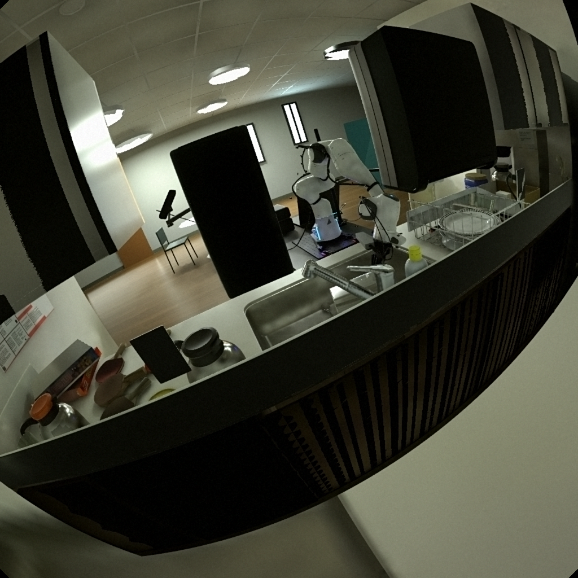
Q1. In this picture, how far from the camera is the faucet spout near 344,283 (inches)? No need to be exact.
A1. 31 in

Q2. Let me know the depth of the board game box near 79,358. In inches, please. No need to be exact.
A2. 34 in

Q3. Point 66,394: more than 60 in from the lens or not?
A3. no

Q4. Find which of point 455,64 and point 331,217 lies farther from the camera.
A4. point 331,217

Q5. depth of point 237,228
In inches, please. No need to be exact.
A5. 18 in

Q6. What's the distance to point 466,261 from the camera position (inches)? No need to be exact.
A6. 28 in

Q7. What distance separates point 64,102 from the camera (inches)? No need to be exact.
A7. 11 in

